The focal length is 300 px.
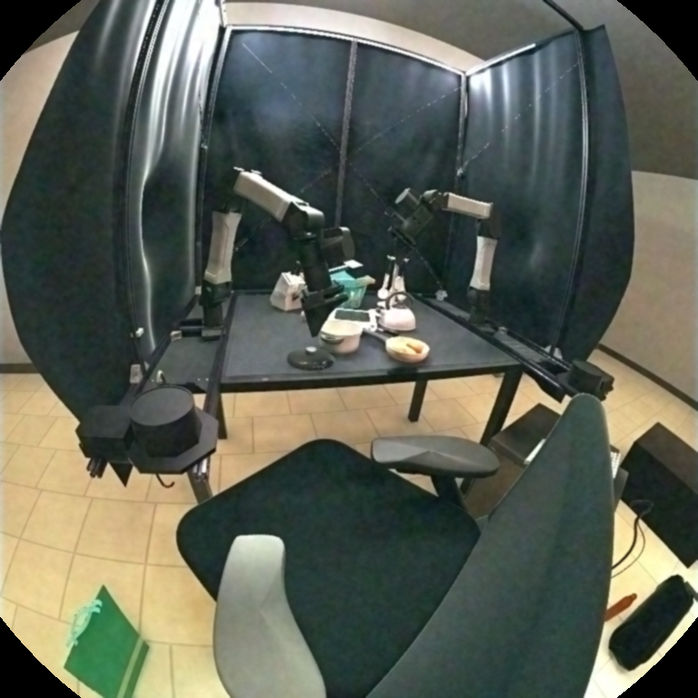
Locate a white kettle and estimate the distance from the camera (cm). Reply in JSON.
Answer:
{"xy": [400, 321], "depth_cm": 95.8}

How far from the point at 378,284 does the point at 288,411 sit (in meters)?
0.921

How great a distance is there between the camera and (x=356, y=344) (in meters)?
0.786

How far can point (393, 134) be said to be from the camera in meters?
1.138

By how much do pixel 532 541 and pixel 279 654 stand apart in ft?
0.999

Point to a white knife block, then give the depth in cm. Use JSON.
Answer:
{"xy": [284, 283], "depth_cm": 103.3}

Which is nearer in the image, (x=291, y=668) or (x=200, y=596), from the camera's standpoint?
(x=291, y=668)

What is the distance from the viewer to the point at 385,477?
0.672 m

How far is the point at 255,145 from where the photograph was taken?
40.04 inches

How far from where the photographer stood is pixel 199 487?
2.660ft

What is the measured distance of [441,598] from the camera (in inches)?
15.29

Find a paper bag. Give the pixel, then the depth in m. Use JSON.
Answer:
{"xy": [104, 589], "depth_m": 0.390}

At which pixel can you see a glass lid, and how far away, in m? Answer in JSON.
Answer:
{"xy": [308, 363], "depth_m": 0.682}

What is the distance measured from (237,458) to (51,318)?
1.204 metres

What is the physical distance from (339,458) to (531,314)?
2.925ft

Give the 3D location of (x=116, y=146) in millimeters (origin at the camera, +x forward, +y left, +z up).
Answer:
(340, 414, 360)

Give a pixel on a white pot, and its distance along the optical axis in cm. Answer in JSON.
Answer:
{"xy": [339, 339], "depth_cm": 73.7}

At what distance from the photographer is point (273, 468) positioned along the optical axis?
0.665m

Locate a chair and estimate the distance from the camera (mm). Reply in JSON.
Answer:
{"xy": [401, 570], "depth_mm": 446}

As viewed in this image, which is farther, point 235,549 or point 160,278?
point 160,278

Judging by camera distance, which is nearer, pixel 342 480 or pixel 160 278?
pixel 342 480

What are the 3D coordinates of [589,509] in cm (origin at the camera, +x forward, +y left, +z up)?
(17.9, -21.0, -14.0)

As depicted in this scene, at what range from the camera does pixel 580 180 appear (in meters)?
0.688
